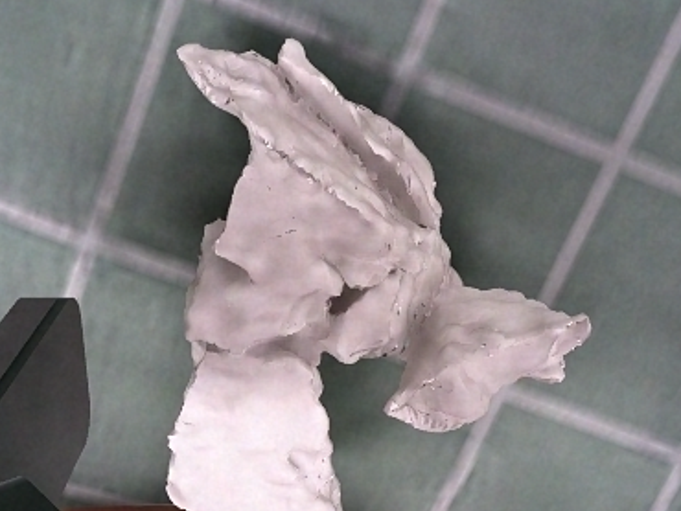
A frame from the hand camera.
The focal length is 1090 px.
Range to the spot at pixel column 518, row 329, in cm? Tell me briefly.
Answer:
The spot at pixel column 518, row 329 sits about 16.0 centimeters away.
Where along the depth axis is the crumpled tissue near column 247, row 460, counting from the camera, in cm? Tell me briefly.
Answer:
The camera is 17.0 centimeters from the crumpled tissue near column 247, row 460.
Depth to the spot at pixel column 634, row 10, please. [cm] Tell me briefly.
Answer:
Looks like 17.5 centimeters.
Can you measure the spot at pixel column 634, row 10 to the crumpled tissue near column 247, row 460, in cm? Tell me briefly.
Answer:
Best guess: 9.4 centimeters.
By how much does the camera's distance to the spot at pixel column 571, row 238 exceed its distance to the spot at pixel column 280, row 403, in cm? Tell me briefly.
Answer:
Looks like 2.6 centimeters.
